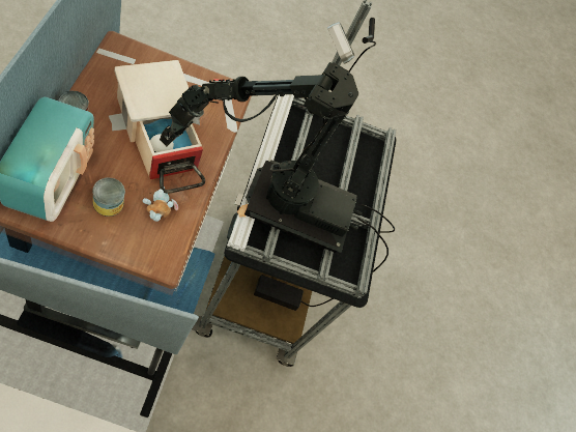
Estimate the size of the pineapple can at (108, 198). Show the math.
Physical size ≈ 8.0 cm
Endpoints: (108, 178), (108, 216)
Size in the image = 216 − 178 = 38 px
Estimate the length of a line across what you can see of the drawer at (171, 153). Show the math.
Physical size ≈ 13.6 cm
Endpoints: (143, 159), (201, 147)
Size in the image = √((201 − 143)² + (159 − 147)²) = 59 px
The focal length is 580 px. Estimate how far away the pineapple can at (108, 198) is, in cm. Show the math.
Distance = focal length × physical size / size in the image = 580 × 8.0 / 38 = 122.1 cm
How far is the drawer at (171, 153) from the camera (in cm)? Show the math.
Distance = focal length × physical size / size in the image = 580 × 13.6 / 59 = 133.7 cm
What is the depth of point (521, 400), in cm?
197.9
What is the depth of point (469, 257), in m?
2.217
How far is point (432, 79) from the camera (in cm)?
265.3
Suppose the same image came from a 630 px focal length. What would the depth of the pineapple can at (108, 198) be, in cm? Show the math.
Distance = focal length × physical size / size in the image = 630 × 8.0 / 38 = 132.6 cm
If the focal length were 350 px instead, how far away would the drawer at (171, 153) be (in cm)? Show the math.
Distance = focal length × physical size / size in the image = 350 × 13.6 / 59 = 80.7 cm
